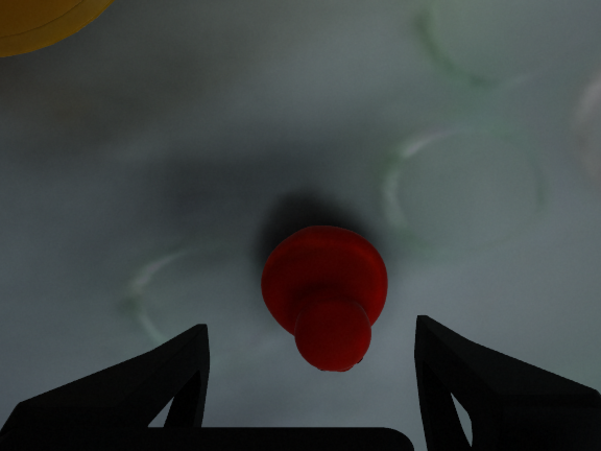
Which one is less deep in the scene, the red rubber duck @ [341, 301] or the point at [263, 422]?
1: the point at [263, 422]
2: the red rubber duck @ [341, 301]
2
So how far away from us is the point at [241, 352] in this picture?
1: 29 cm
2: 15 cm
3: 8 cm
1
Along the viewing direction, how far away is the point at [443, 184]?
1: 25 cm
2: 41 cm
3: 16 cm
1
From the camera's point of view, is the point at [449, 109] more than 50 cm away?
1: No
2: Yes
1
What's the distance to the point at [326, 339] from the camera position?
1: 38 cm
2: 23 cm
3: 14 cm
2
